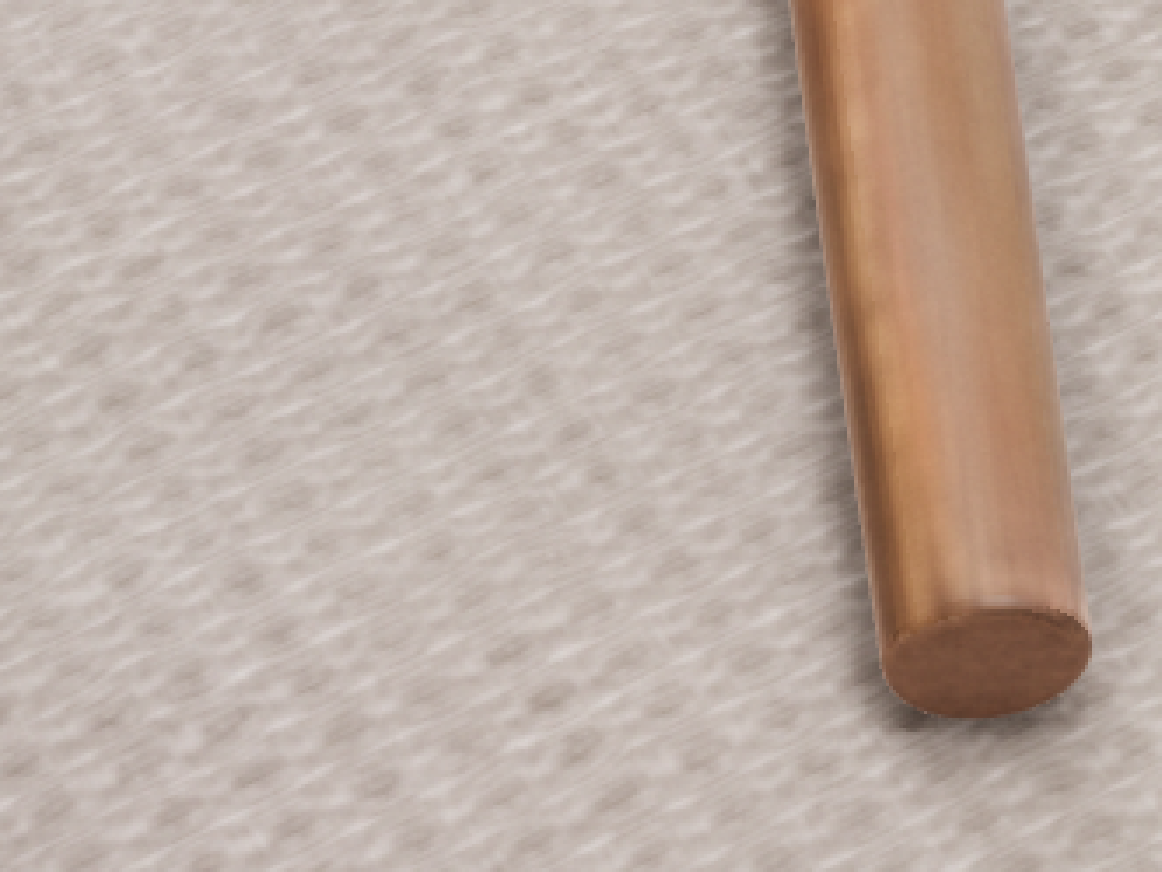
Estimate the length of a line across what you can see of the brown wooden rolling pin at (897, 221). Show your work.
Real span ≈ 2.7 cm
Edges: (819, 232), (1035, 203)
Span in the image = sqrt((1035 - 819)^2 + (232 - 203)^2) = 218 px
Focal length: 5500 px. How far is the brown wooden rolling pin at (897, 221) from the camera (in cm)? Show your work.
Depth = focal length * real span / span in the image = 5500 * 2.7 / 218 = 68.1 cm
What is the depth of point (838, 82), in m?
0.685
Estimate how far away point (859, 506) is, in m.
0.659
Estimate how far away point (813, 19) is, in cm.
69.3
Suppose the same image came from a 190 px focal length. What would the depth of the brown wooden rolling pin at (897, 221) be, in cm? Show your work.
Depth = focal length * real span / span in the image = 190 * 2.7 / 218 = 2.4 cm
